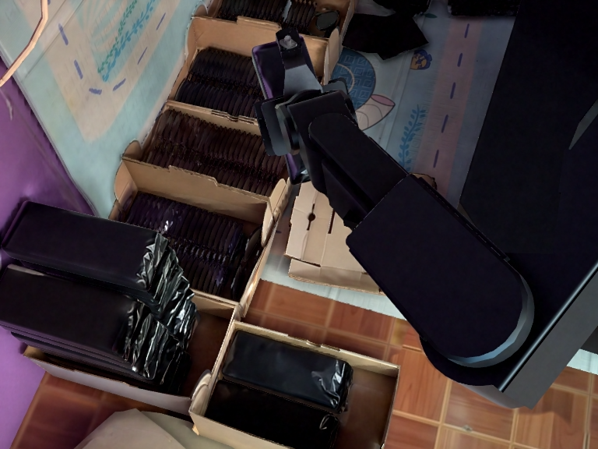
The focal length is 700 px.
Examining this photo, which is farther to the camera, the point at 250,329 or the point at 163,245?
the point at 250,329

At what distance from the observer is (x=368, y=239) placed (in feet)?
1.864

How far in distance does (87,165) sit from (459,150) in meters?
0.630

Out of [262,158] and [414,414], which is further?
[262,158]

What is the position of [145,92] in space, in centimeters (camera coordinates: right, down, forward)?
(-25.6, -22.1, 117.1)

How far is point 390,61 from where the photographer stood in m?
1.336

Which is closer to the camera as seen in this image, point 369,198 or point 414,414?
point 369,198

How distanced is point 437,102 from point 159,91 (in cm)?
50.4

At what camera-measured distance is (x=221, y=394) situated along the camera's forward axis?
1.020m

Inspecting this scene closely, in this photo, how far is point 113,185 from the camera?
1146mm

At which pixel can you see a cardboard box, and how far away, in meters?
[142,149], 1.212 meters

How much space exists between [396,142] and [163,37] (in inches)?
17.41

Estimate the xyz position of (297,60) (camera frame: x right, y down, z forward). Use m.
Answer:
(-0.002, -0.191, 0.814)

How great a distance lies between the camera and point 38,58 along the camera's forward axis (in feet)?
2.805

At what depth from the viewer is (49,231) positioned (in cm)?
89.2

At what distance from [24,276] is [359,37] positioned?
784mm

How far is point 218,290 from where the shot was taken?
3.708 feet

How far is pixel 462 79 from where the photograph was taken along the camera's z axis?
131.0cm

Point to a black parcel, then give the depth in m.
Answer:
[328, 394], 1.009 m
